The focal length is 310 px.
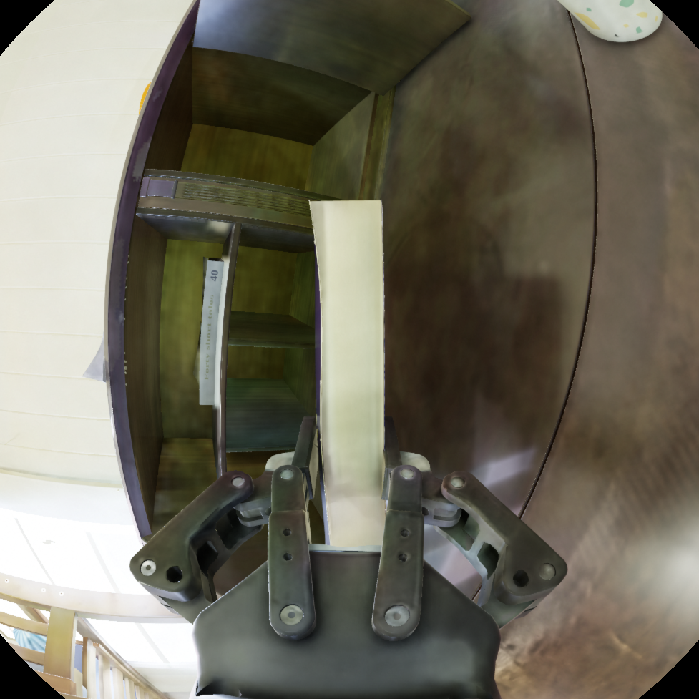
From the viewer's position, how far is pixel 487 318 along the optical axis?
178mm

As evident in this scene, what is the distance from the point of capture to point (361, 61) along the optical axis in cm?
22.8

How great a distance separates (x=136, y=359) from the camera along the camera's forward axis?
292 millimetres

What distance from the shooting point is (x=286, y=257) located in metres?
0.527

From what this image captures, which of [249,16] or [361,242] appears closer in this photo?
[361,242]

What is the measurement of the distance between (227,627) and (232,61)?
0.453 meters

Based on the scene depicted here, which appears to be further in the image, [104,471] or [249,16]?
[104,471]

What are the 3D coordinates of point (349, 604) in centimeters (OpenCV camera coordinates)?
(0.0, 6.8, 6.4)

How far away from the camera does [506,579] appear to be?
0.064m

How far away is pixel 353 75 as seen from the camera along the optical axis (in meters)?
0.250

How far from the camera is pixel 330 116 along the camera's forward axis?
375 mm

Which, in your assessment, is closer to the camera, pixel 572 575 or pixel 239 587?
pixel 239 587

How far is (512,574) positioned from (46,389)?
2.353 feet

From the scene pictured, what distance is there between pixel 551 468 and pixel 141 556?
0.180 metres

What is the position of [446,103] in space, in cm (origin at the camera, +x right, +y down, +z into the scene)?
(8.1, -20.8, 19.9)

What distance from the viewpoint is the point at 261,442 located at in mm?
340

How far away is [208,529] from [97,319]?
0.544 meters
